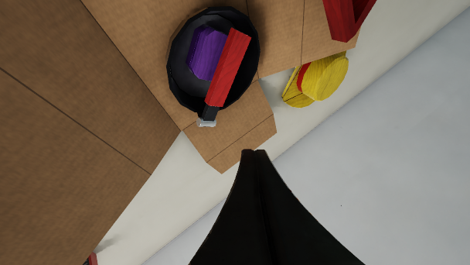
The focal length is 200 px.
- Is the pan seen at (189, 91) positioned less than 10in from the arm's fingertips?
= Yes.
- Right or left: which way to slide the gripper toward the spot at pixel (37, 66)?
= left
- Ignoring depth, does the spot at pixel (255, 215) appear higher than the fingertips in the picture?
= No.
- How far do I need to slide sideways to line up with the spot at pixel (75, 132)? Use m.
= 0.125 to the left
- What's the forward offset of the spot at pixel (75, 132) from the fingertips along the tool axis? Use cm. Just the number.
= 4.2
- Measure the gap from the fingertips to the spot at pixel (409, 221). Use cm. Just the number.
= 40.7
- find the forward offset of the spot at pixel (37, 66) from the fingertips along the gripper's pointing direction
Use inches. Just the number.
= 1.7
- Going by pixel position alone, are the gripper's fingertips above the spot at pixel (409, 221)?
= Yes.
